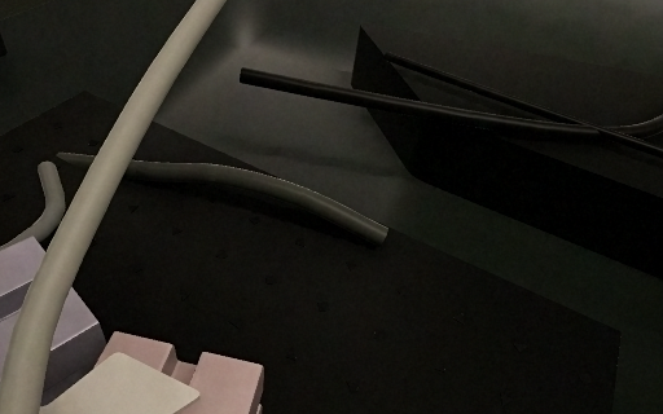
Given the spot at pixel (x=661, y=88) and the spot at pixel (x=64, y=348), the farther one from the lens is the spot at pixel (x=661, y=88).
The spot at pixel (x=35, y=282) sits 11 cm from the camera.
Out of the spot at pixel (x=115, y=408) and the spot at pixel (x=34, y=111), the one further from the camera is the spot at pixel (x=34, y=111).
